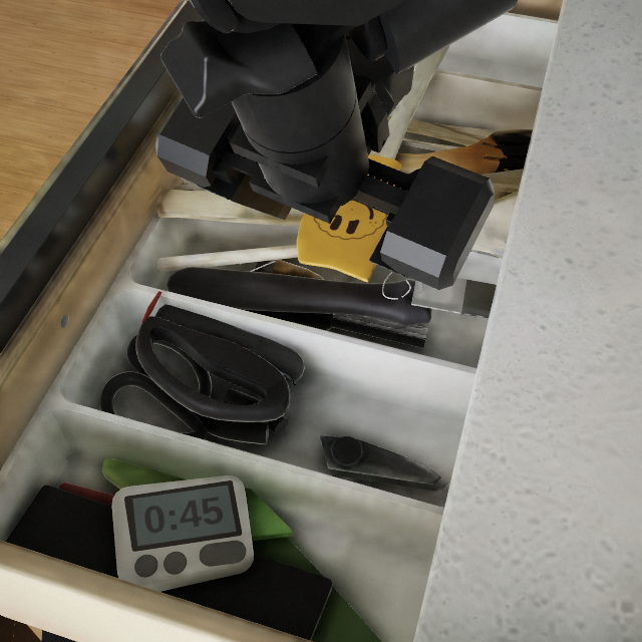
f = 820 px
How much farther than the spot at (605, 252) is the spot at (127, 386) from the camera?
13.8 cm

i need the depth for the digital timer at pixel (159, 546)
42.7 cm

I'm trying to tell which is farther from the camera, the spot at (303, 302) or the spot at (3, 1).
The spot at (3, 1)

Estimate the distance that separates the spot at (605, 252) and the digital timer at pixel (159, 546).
27.0 cm

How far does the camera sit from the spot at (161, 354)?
54.6 cm

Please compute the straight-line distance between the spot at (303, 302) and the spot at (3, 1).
197.8 cm

